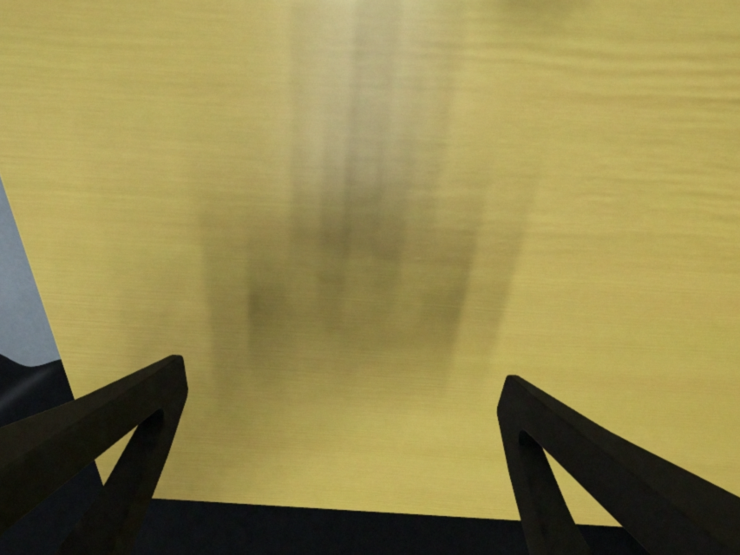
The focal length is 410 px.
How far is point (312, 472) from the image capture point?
302 millimetres

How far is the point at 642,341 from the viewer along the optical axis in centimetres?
25.2

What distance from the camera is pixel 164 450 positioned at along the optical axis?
10.2cm

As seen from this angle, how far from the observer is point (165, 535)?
2.350ft

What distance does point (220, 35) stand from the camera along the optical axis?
179mm

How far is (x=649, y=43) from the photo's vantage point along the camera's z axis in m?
0.184

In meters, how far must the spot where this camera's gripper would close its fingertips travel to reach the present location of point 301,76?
0.143

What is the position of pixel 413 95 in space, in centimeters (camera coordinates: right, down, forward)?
(2.0, -8.4, 19.1)

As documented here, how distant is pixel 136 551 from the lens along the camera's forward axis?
697mm

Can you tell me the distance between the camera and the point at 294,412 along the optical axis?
10.87 inches

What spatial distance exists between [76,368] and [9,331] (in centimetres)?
114.3

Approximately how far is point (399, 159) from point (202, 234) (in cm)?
11.3

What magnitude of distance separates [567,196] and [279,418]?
223 mm

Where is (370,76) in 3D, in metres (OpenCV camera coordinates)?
(0.000, -0.092, 0.187)

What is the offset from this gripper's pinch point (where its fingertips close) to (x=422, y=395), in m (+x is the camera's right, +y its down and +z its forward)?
(0.042, 0.048, 0.154)

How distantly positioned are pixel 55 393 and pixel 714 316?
131.0 cm

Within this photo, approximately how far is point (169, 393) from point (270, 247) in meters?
0.129

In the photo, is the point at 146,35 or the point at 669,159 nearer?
the point at 146,35

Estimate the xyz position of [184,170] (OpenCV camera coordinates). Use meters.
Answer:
(-0.095, -0.055, 0.204)

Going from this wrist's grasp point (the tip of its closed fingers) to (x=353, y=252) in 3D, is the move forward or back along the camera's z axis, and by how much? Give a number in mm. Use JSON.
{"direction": "forward", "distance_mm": 109}

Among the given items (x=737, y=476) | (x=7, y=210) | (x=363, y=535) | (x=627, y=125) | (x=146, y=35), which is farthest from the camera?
(x=7, y=210)

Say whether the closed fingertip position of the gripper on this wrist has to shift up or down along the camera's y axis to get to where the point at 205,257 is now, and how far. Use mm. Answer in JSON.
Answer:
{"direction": "up", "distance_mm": 41}

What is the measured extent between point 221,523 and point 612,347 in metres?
0.779

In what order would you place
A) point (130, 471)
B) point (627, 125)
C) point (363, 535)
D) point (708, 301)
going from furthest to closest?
point (363, 535), point (708, 301), point (627, 125), point (130, 471)

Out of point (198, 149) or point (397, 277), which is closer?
point (198, 149)

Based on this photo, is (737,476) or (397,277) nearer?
(397,277)

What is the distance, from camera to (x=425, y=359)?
0.257m
